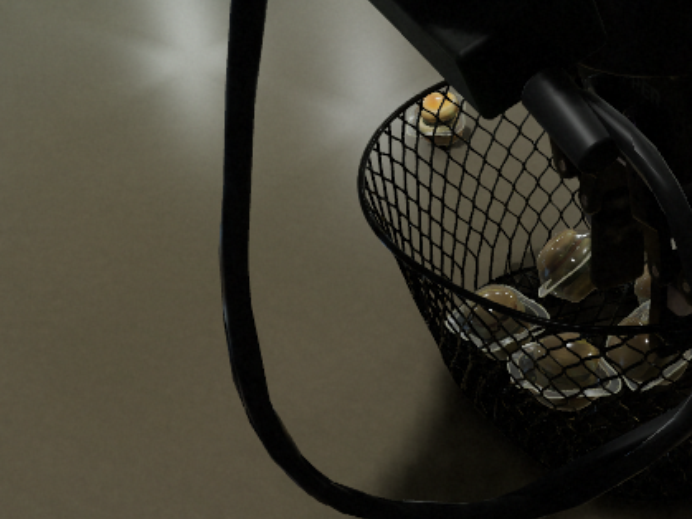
Please determine whether the black wire mesh basket seen at (x=415, y=281) is closer to the camera than the surface at (x=174, y=215). yes
Quick one: depth of the surface at (x=413, y=61) (cm)? Tell me briefly. The camera is 70.0 cm from the surface at (x=413, y=61).
Which is more close to camera, the surface at (x=71, y=247) or the surface at (x=205, y=475)? Tell me briefly. The surface at (x=205, y=475), by the look of it.
Depth of the surface at (x=121, y=161) from the viewer (cm)? Tell me briefly. Its depth is about 65.3 cm.
is the camera less than 60 cm away from the surface at (x=63, y=14) no
